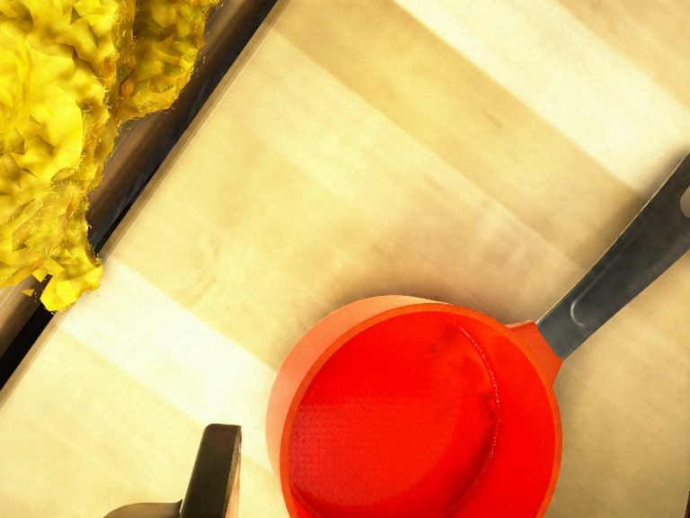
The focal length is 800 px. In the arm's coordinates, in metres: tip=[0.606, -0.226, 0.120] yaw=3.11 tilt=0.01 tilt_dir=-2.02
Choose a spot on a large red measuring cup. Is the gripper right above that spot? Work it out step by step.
Large red measuring cup: pixel (482, 438)
Where the gripper would land: (418, 362)
Offset right in the picture ≈ 0.022 m
Offset up in the picture ≈ -0.021 m
Picture right, in the arm's axes = (cos(yaw), sin(yaw)) = (cos(3.11), sin(3.11)) = (-1.000, 0.032)
Picture up, in the arm's axes = (-sin(yaw), cos(yaw)) = (-0.032, -1.000)
Move = offset right × picture right + offset up × picture up = 0.022 × (-1.000, 0.032) + (-0.021) × (-0.032, -1.000) = (-0.021, 0.022) m
New position = tip + move = (0.606, -0.226) + (-0.021, 0.022) = (0.585, -0.204) m
Distance to move = √((-0.021)² + 0.022²) = 0.030 m
Lined up (within 0.02 m)? 0.030 ≥ 0.02, so no
